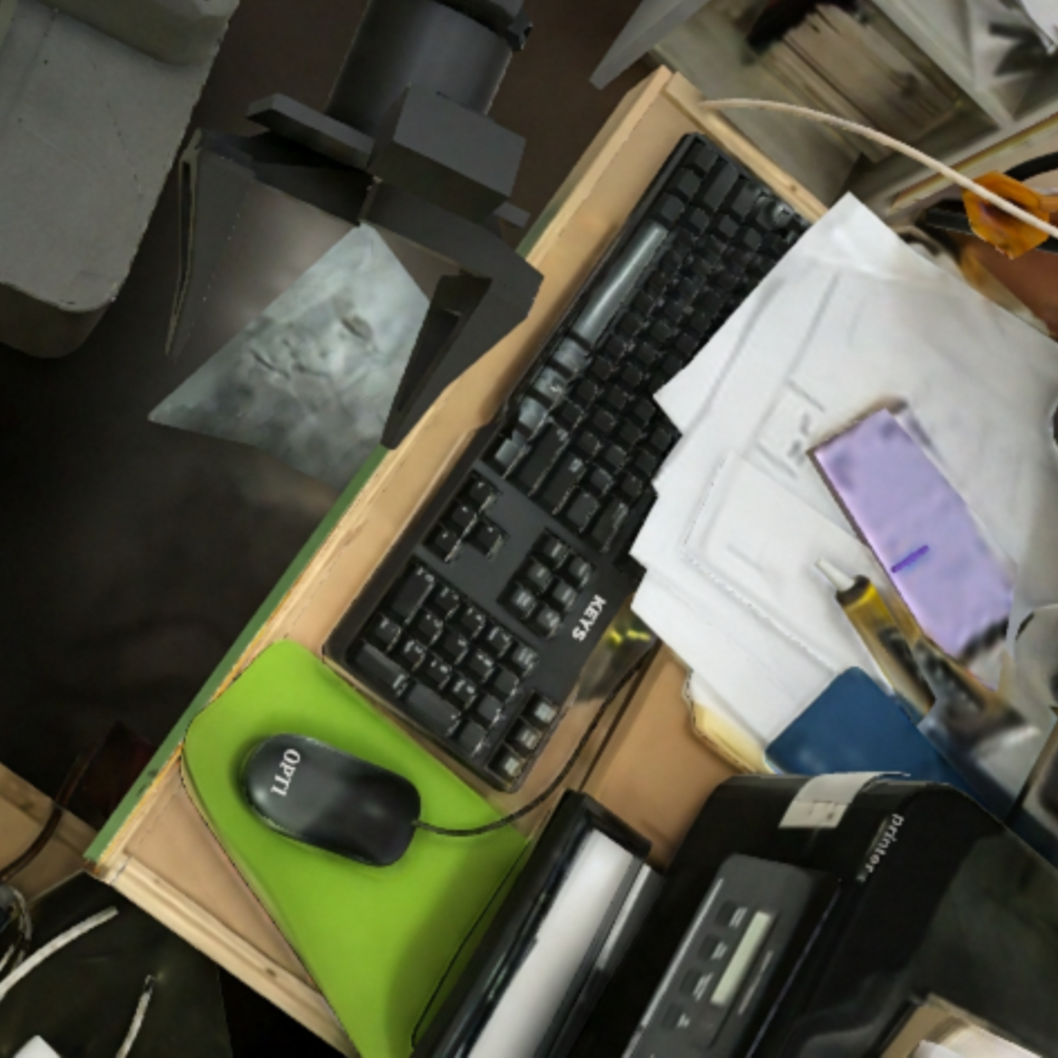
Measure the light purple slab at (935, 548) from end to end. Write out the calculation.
Actual size ≈ 18.3 cm
Edges: (856, 423), (1003, 655)
Apparent size = √((1003 − 856)² + (655 − 423)²) = 275 px
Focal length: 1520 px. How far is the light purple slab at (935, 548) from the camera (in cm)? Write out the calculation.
Distance = focal length × actual size ÷ apparent size = 1520 × 18.3 ÷ 275 = 101.1 cm
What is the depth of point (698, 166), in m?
1.032
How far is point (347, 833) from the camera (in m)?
0.877
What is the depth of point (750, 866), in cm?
78.6
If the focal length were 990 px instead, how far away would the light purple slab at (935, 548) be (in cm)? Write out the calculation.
Distance = focal length × actual size ÷ apparent size = 990 × 18.3 ÷ 275 = 65.9 cm
